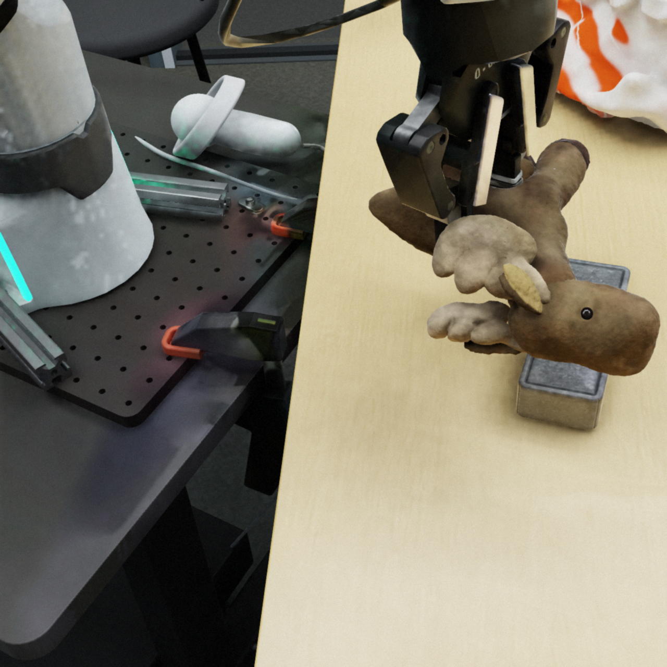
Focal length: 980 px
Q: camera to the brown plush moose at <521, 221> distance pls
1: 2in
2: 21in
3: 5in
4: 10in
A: 2
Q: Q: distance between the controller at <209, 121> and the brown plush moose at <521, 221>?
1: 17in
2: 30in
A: 1
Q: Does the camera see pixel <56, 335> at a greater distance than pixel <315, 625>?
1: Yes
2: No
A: 1
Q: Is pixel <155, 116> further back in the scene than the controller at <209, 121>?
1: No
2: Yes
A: 2
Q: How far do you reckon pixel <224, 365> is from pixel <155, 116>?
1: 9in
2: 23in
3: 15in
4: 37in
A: 3
